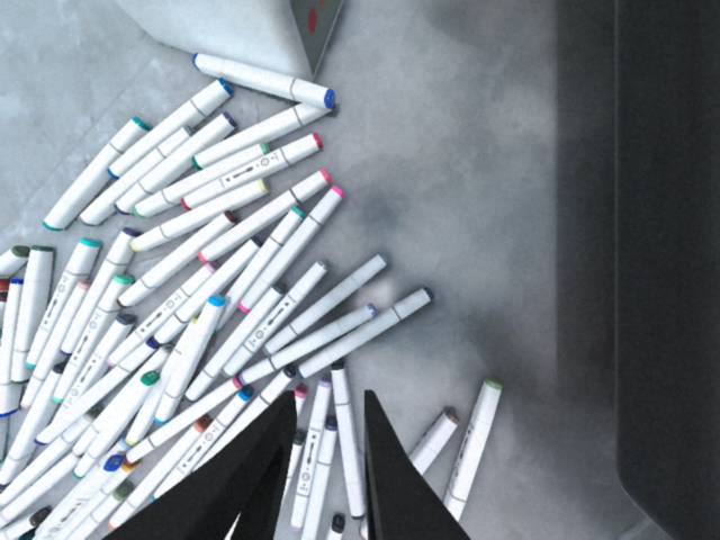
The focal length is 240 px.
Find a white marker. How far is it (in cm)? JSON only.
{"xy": [479, 415], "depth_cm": 21.8}
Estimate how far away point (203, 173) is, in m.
0.233
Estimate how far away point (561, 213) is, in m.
0.222
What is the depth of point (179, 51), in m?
0.248
